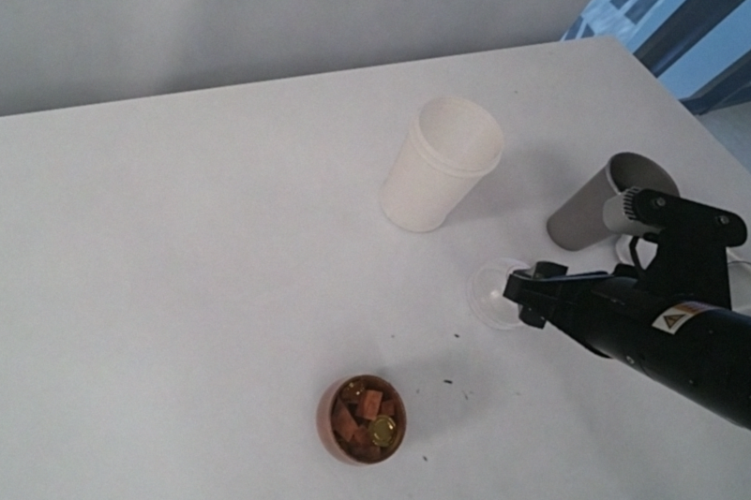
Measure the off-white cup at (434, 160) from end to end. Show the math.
Physical size ≈ 16.7 cm
Opposite edges: (384, 212), (484, 109)
Size in the image = √((484 − 384)² + (212 − 109)²) = 144 px
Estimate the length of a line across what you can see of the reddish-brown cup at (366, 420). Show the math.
Physical size ≈ 8.0 cm
Opposite edges: (315, 420), (406, 420)
Size in the image = 406 − 315 = 91 px
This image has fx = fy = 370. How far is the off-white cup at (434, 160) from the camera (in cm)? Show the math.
Depth = focal length × physical size ÷ size in the image = 370 × 16.7 ÷ 144 = 42.9 cm
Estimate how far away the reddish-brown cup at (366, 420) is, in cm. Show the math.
Depth = focal length × physical size ÷ size in the image = 370 × 8.0 ÷ 91 = 32.5 cm
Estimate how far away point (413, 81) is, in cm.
62.4
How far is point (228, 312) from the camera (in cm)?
40.0
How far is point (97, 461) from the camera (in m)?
0.324
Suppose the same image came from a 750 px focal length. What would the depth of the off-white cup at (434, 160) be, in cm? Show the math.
Depth = focal length × physical size ÷ size in the image = 750 × 16.7 ÷ 144 = 87.0 cm
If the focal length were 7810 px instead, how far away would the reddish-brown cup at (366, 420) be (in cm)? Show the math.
Depth = focal length × physical size ÷ size in the image = 7810 × 8.0 ÷ 91 = 686.6 cm
